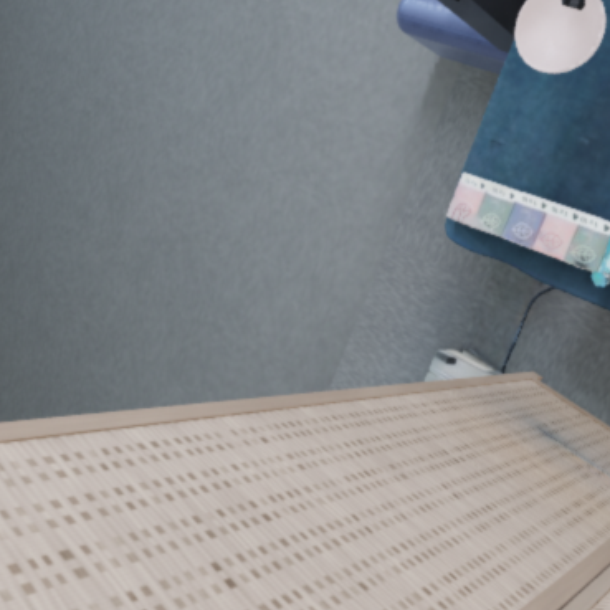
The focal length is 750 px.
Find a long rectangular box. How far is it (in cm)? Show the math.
Position in the image: (541, 232)
Edge pixels: (453, 197), (606, 248)
Span in the image = sqrt((606 - 453)**2 + (248 - 197)**2) = 161 px
True span ~ 26.7 cm
Distance from the camera = focal length * true span / span in the image = 750 * 26.7 / 161 = 124.4 cm
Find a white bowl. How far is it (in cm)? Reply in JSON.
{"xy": [571, 42], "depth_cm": 103.0}
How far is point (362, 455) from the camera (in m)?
1.083
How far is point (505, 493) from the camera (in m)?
1.188
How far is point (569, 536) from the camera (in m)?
1.148
